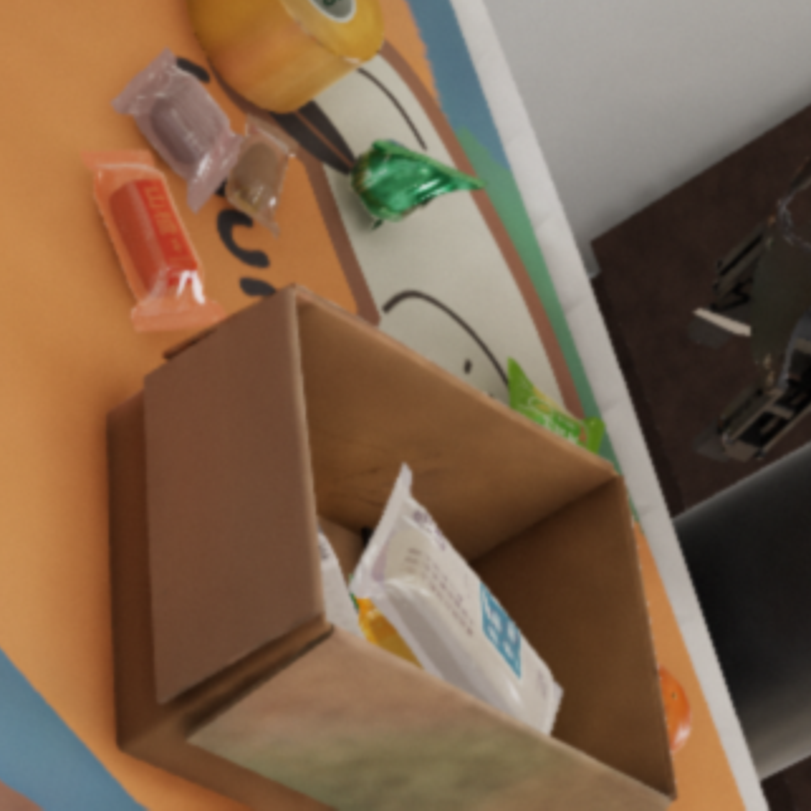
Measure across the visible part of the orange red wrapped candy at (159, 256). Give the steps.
Physical span: about 7.7 cm
Edge pixels: (126, 149), (182, 328)
Span in the image = sqrt((182 - 126)^2 + (328 - 149)^2) = 188 px
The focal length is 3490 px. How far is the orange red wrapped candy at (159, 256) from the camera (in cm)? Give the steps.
Depth = focal length * physical span / span in the image = 3490 * 7.7 / 188 = 142.9 cm
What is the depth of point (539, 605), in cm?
136.9
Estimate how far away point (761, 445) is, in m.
1.427
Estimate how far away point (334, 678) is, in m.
1.182
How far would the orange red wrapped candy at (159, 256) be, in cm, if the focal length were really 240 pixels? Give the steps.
Depth = focal length * physical span / span in the image = 240 * 7.7 / 188 = 9.8 cm
